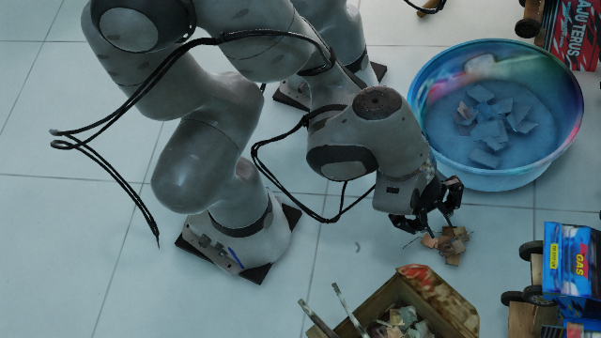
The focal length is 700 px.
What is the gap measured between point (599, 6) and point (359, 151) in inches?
24.84

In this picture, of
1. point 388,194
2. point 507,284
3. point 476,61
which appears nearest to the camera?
point 388,194

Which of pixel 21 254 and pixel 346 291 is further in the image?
pixel 21 254

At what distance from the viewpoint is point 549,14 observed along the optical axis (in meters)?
1.376

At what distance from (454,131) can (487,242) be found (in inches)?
9.35

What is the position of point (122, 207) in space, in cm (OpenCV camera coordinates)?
(-38.0, 8.3, 150.0)

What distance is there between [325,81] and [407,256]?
1.366 feet

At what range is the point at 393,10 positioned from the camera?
5.478 feet

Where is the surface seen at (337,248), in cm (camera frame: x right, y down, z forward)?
(7.2, 15.4, 136.1)

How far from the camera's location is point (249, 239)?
4.232 ft

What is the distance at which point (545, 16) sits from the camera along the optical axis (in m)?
1.383

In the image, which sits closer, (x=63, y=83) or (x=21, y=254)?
(x=21, y=254)

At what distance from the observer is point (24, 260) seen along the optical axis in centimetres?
147.1

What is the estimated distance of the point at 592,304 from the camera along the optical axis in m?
0.906

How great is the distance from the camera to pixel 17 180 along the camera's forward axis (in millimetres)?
1590

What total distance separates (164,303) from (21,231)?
392mm

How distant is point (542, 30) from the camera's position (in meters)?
1.480
